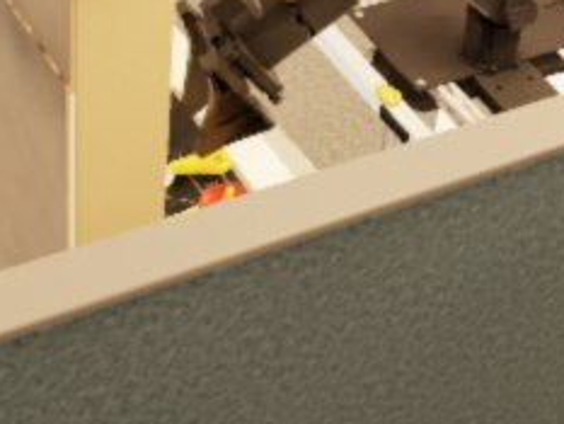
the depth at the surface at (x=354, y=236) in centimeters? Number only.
97.0
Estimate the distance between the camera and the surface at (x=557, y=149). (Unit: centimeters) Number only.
101.3
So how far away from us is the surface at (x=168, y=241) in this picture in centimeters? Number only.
91.9
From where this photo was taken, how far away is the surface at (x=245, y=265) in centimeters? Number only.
93.3
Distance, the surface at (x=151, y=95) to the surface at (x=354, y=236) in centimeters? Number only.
24.6
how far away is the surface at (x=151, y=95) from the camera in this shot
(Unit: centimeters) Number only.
114.8
